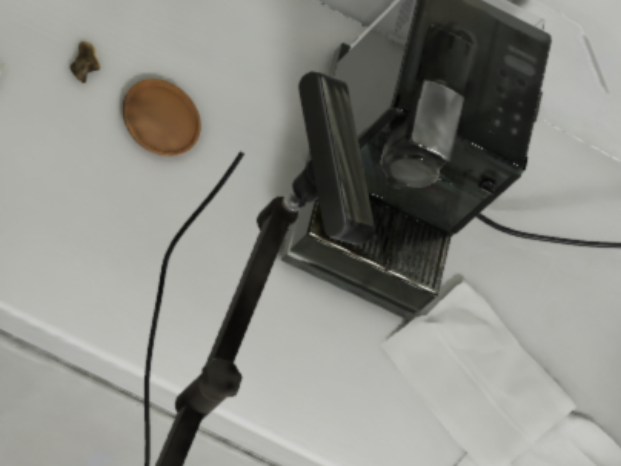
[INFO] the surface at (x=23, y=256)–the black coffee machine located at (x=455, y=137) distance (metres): 0.49
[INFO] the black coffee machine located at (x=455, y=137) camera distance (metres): 4.21
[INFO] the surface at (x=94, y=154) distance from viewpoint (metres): 4.28
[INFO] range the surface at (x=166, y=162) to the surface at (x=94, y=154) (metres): 0.09
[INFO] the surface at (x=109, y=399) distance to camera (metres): 4.24
